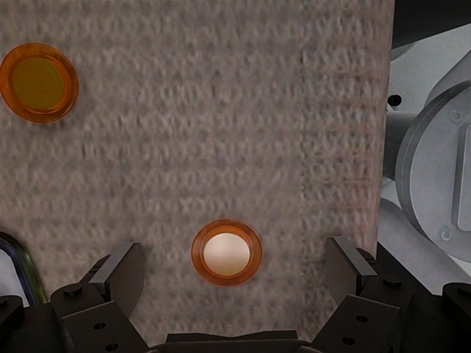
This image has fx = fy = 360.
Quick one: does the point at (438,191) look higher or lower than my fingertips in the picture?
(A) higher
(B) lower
(A)
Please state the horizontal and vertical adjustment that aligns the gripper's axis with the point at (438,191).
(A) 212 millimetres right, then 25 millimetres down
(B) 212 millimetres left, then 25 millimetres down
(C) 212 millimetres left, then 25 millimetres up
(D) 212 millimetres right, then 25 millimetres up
(A)
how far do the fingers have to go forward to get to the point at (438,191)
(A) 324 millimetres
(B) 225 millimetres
(B)
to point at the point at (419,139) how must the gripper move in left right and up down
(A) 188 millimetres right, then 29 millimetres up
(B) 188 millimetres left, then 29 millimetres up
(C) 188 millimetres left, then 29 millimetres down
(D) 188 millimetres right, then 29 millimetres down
(A)
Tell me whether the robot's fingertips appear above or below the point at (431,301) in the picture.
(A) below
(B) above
(B)
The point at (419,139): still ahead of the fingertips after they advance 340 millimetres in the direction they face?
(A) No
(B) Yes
(A)
